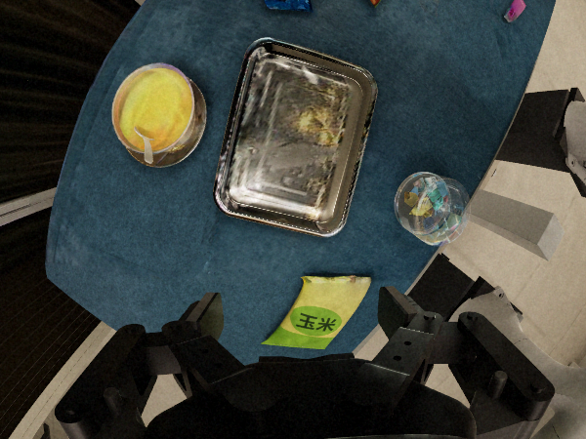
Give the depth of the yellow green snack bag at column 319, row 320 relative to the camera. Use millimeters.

Approximately 427 millimeters.

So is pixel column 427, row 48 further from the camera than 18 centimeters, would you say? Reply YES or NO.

YES.

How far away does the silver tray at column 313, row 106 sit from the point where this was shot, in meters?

Approximately 0.373 meters.

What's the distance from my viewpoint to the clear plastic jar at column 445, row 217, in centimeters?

Approximately 35.5 centimeters.

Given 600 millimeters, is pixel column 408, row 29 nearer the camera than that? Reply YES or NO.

YES.

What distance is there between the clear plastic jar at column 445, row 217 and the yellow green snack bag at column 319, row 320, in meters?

Approximately 0.248 meters.

